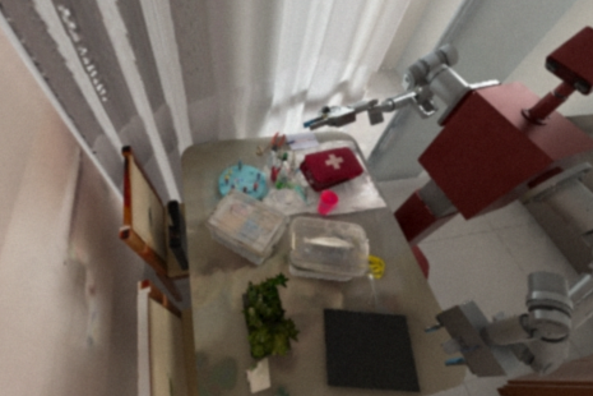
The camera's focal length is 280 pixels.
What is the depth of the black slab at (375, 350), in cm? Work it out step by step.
Physical size: about 26.8 cm
Opposite edges: (325, 346), (413, 353)
Size in pixels = sqrt((413 - 325)^2 + (353 - 346)^2) = 88 px
Depth = focal length * physical size / size in pixels = 280 * 26.8 / 88 = 85.3 cm
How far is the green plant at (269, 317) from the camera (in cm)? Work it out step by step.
Physical size: about 20.1 cm
Opposite edges: (262, 280), (276, 353)
Size in pixels = sqrt((276 - 262)^2 + (353 - 280)^2) = 74 px
Depth = focal length * physical size / size in pixels = 280 * 20.1 / 74 = 76.1 cm
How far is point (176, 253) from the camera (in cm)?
103.4
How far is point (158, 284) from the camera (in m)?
1.632
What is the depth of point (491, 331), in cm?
56.5
